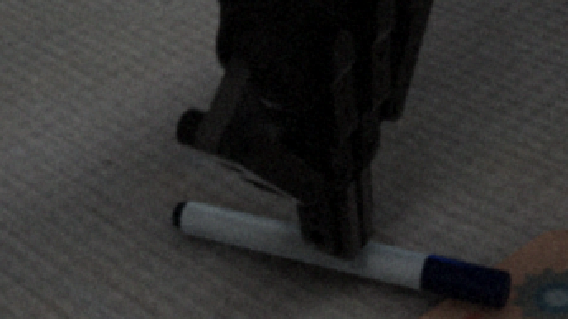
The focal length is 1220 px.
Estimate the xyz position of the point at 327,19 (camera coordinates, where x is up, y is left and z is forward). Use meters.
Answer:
(0.045, -0.014, 0.387)

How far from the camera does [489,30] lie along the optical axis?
2.030 ft

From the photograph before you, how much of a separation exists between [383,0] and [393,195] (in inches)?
5.60

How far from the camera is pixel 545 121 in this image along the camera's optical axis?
0.552 m

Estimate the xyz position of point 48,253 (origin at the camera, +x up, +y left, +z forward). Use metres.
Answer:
(-0.039, 0.098, 0.510)

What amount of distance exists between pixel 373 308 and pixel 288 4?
0.487 feet

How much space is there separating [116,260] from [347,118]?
0.475 feet

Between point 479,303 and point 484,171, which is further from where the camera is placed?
point 484,171

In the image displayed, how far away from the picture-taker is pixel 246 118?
37.7cm

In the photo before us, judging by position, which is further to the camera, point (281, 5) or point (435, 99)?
point (435, 99)

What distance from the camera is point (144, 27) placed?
25.69 inches

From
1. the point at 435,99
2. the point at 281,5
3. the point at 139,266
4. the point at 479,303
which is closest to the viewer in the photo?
the point at 281,5

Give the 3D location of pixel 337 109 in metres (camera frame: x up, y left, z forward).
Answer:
(0.016, -0.018, 0.396)

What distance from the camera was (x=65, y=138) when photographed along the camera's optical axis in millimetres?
577

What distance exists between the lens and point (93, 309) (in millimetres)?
480

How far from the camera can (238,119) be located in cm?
37.3

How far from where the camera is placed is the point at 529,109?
561mm

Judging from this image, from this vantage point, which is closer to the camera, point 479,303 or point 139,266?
point 479,303

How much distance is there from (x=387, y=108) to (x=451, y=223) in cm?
8.5

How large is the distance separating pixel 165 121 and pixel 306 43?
0.689ft

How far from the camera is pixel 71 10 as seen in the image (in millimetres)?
674

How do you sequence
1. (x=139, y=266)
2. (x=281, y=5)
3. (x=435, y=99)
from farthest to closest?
1. (x=435, y=99)
2. (x=139, y=266)
3. (x=281, y=5)

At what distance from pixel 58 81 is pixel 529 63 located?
235 mm
